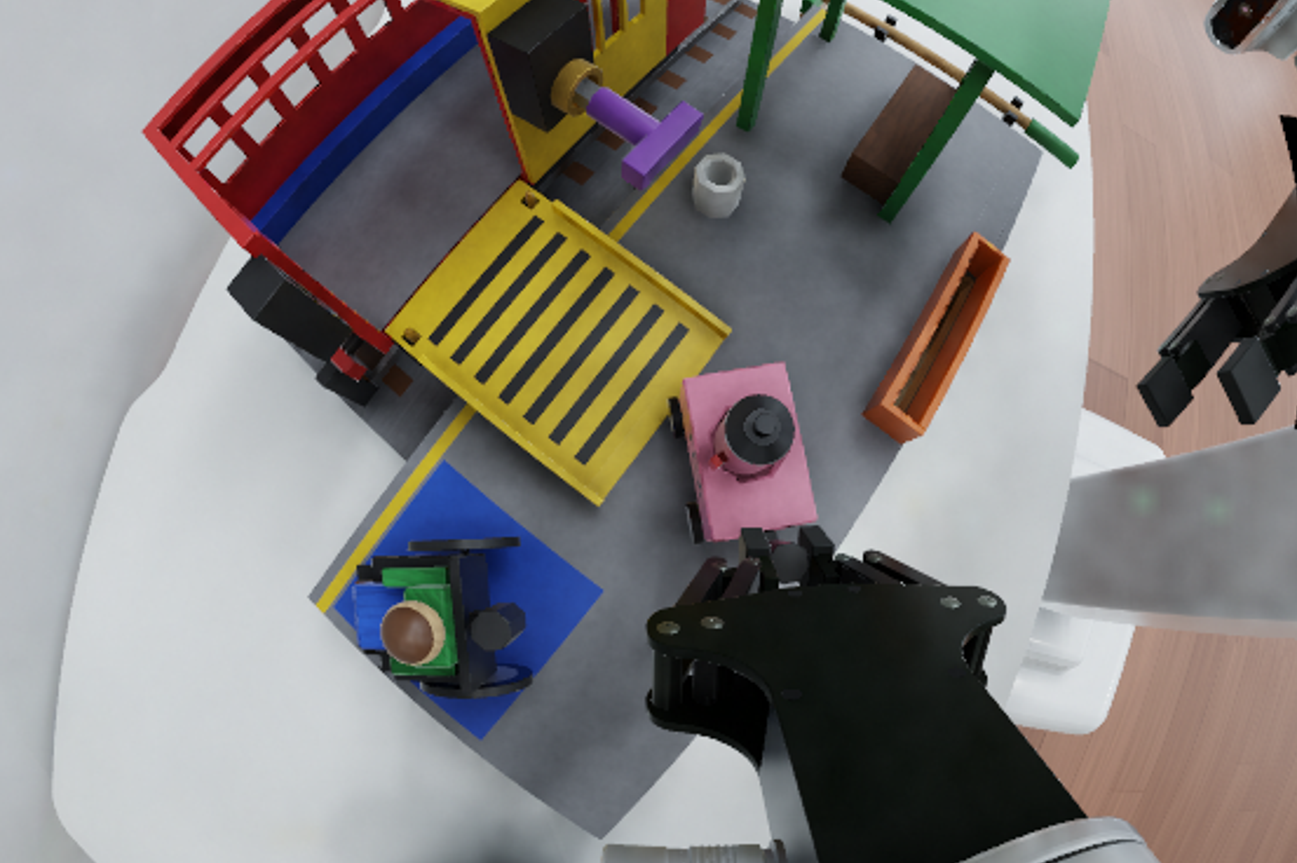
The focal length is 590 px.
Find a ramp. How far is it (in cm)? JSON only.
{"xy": [535, 364], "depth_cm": 25.3}
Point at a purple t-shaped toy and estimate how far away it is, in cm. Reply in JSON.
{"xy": [627, 125], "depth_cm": 19.7}
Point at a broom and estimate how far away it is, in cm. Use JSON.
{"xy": [1042, 132], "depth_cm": 30.7}
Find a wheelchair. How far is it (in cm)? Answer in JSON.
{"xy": [449, 639], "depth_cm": 17.3}
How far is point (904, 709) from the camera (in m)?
0.087
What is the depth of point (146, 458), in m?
0.299
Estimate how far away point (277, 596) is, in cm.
27.8
